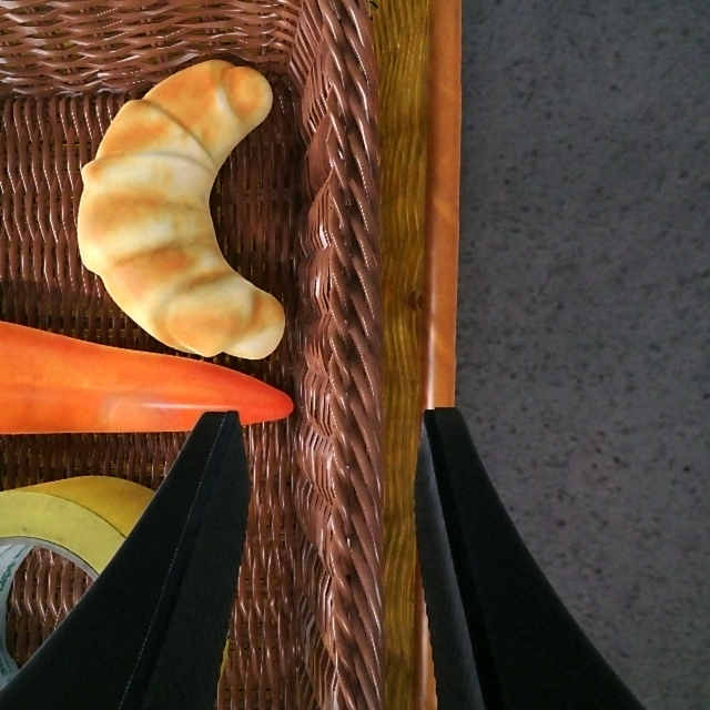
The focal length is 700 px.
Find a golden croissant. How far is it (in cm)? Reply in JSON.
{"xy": [148, 178], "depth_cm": 24.0}
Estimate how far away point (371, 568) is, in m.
0.202
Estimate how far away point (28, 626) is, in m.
0.279
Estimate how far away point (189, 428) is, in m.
0.250
